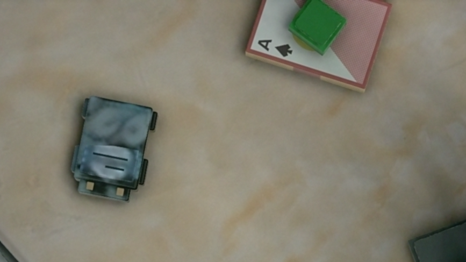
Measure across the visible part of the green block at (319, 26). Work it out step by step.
Physical size: about 3.2 cm
Edges: (299, 11), (335, 38)
Size in the image = sqrt((335 - 299)^2 + (38 - 11)^2) = 45 px
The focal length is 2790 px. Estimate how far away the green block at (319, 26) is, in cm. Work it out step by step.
Depth = focal length * physical size / size in the image = 2790 * 3.2 / 45 = 198.4 cm
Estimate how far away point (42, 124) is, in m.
2.05
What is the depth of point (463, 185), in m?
2.05
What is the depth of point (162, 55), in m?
2.06
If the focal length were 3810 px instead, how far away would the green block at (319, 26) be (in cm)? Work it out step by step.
Depth = focal length * physical size / size in the image = 3810 * 3.2 / 45 = 270.9 cm
